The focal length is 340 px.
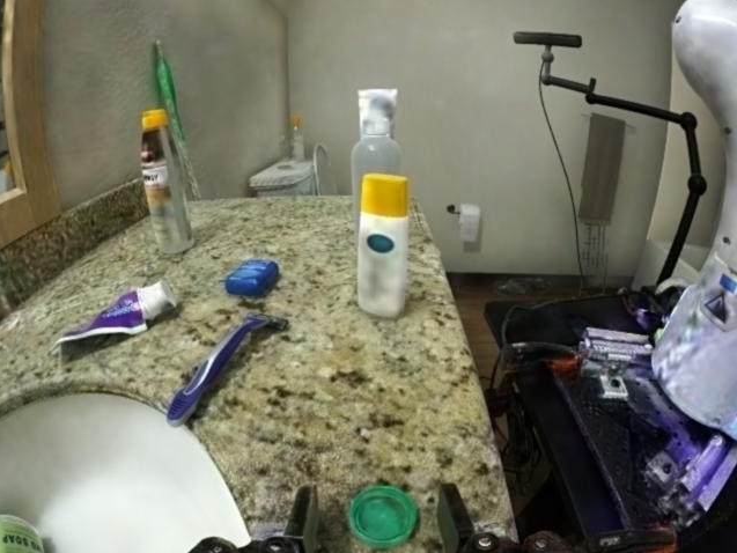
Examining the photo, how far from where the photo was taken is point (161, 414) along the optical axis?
0.696 ft

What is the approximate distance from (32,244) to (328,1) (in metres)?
1.700

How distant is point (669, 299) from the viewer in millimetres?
368

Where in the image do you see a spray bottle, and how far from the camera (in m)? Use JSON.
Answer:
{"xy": [166, 191], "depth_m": 0.368}

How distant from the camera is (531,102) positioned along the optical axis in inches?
58.85

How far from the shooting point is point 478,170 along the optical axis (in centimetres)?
170.0

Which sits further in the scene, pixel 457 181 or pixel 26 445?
pixel 457 181

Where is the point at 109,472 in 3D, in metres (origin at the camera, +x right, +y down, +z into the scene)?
(-0.258, 0.195, 0.226)

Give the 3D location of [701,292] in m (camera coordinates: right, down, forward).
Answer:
(0.317, 0.015, 0.210)

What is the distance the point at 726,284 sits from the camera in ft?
0.579

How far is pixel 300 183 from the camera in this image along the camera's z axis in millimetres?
1205

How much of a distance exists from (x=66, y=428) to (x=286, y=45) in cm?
178.0

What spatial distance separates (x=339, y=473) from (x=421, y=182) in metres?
1.734

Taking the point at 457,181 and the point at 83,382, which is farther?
the point at 457,181

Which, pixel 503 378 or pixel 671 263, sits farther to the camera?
pixel 671 263

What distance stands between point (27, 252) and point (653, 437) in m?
0.803

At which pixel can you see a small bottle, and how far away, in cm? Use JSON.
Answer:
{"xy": [387, 281], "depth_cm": 26.5}

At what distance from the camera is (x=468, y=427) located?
18.1 centimetres

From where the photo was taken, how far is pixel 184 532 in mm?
198

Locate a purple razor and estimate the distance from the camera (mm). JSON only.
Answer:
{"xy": [214, 358], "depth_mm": 206}
